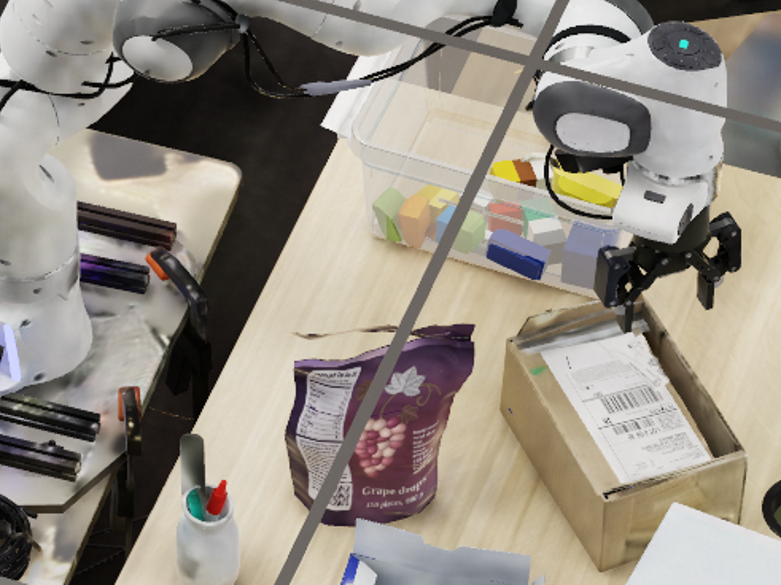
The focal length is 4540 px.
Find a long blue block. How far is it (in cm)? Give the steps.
Pixel: (533, 267)
Edge pixels: (487, 253), (542, 271)
Apparent size = √((542 − 487)² + (271 − 253)²) = 58 px
Real size ≈ 6.2 cm
Distance = focal length × real size ÷ apparent size = 4540 × 6.2 ÷ 58 = 485.3 cm
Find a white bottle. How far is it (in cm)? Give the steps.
Pixel: (202, 544)
Edge pixels: (176, 534), (239, 534)
Apparent size = 239 − 176 = 63 px
Real size ≈ 6.2 cm
Distance = focal length × real size ÷ apparent size = 4540 × 6.2 ÷ 63 = 446.8 cm
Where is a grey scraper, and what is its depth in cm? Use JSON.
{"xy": [196, 455], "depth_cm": 441.3}
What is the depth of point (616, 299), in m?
4.356
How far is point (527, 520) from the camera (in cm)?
455.0
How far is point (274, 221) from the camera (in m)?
6.019
